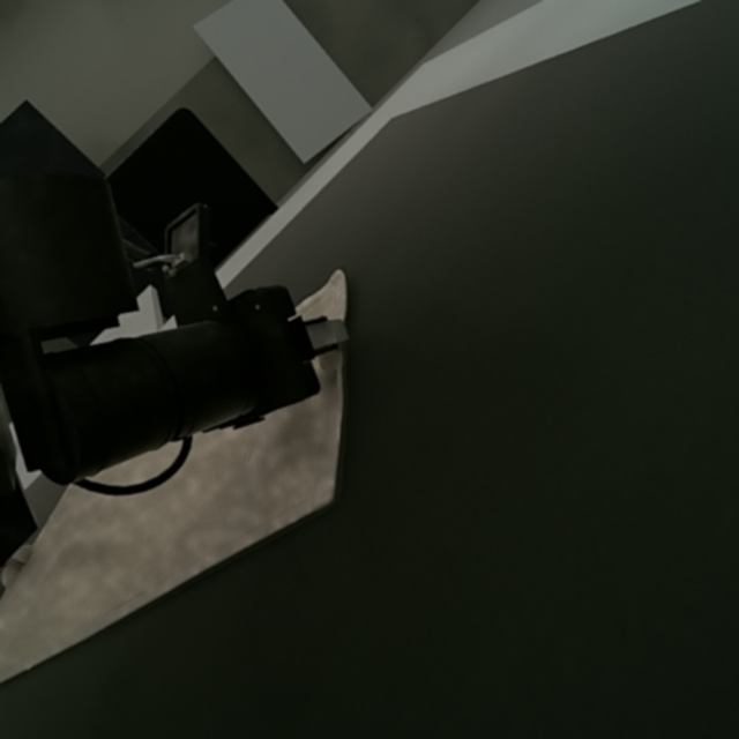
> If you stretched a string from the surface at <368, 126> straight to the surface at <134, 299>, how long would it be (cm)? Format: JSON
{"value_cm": 95.4}
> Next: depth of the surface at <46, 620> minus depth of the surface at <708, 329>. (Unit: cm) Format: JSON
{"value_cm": 20.7}
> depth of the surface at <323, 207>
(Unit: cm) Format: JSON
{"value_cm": 77.3}
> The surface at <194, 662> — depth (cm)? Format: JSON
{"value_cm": 26.6}
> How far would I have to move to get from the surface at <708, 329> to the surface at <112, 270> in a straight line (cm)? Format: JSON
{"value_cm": 24.1}
